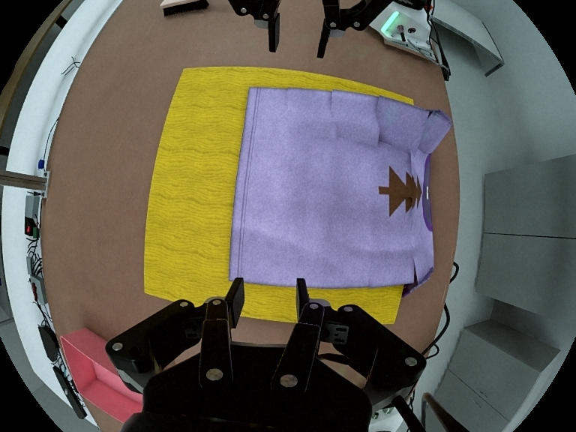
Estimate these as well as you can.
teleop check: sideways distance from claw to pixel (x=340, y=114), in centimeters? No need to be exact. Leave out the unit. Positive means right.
10

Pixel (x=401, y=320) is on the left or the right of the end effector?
right

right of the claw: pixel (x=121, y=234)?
No

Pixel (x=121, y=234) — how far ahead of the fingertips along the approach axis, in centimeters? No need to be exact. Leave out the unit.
22

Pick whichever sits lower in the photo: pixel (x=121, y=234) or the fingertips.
The fingertips

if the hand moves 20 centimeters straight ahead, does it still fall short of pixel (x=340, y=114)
No

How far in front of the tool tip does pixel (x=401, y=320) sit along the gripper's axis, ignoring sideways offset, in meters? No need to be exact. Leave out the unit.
0.20

